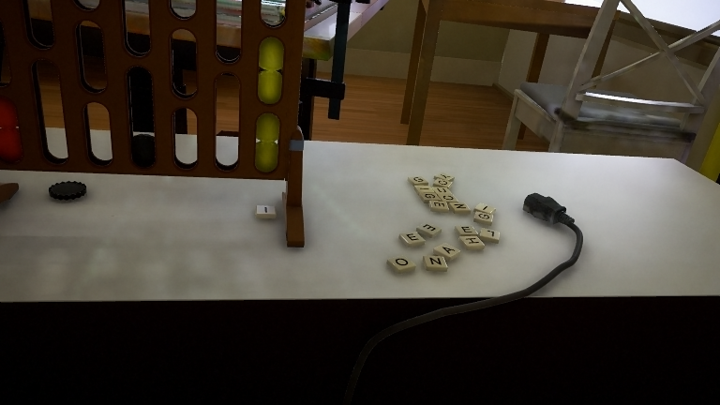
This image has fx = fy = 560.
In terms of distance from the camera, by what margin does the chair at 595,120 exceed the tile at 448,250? Looks like 44.0 inches.
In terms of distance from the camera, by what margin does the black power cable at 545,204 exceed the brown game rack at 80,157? Looks like 5.1 inches.
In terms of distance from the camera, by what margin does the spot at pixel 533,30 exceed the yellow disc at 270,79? Looks like 58.9 inches.
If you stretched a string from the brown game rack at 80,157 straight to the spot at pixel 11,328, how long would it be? Roughly 5.7 inches.
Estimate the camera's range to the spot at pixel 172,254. Estimated at 18.3 inches.
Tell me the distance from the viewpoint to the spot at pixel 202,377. Approximately 18.0 inches.
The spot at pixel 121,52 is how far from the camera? The camera is 17.3 inches from the spot at pixel 121,52.
